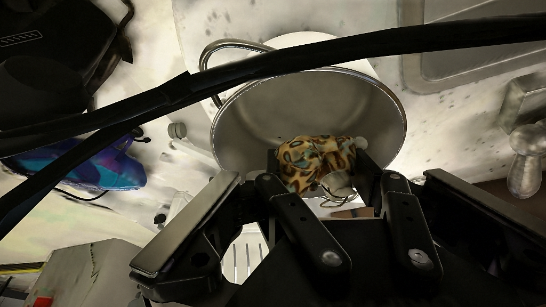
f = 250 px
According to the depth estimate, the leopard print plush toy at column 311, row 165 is 0.128 m from the camera.
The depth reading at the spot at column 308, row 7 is 0.159 m.
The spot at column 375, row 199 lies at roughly 0.132 m from the camera.
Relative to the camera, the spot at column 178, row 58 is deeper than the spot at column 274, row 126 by 0.557 m.
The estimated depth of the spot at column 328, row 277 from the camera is 0.066 m.
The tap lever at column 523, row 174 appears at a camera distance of 0.203 m.
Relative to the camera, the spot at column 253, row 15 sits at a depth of 0.162 m.
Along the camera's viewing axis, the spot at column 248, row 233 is 0.638 m out.
